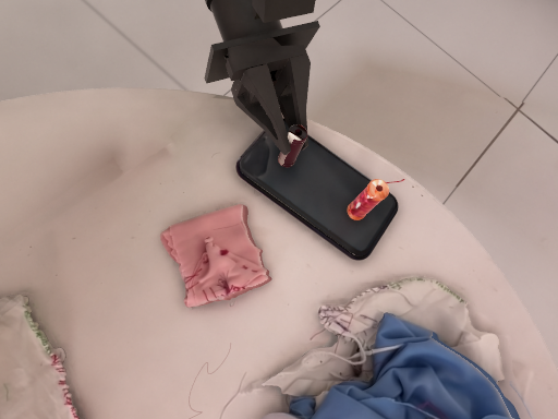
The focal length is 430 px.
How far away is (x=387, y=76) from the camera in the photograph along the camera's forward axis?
132.5cm

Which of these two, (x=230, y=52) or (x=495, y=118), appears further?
(x=495, y=118)

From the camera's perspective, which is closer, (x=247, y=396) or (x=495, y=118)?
(x=247, y=396)

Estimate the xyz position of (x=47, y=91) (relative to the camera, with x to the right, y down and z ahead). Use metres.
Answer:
(-0.609, -0.311, 1.126)

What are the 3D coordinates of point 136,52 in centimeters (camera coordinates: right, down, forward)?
(-40.2, -44.2, 120.9)

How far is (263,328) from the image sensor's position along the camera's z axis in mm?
381

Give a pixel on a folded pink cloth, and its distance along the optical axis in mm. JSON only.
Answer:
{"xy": [210, 275], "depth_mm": 376}

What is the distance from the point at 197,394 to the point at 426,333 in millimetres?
202

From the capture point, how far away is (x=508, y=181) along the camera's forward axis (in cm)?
126.4

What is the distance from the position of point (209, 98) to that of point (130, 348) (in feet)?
0.842

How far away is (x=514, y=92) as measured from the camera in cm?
138.8

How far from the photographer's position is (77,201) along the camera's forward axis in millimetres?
393

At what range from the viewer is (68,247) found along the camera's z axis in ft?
1.241

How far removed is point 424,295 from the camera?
16.00 inches

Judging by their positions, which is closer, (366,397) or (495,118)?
(366,397)

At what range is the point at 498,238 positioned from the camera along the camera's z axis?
1194 mm

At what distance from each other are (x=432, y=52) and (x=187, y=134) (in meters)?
1.201

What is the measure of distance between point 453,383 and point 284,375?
13.9 cm
